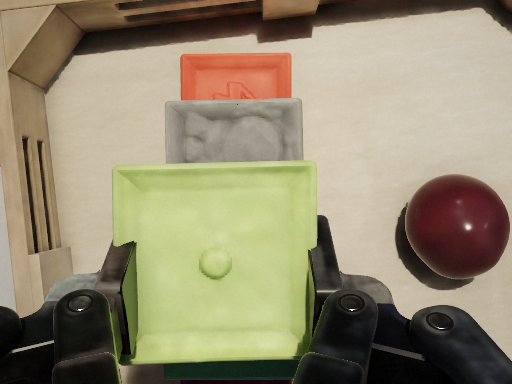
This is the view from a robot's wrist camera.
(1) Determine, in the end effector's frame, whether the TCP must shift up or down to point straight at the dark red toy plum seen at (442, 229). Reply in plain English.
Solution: In the gripper's frame, the vertical direction toward the dark red toy plum seen at (442, 229) is down.
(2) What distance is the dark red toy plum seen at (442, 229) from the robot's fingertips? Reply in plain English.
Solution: The dark red toy plum seen at (442, 229) sits 0.148 m from the gripper's fingertips.
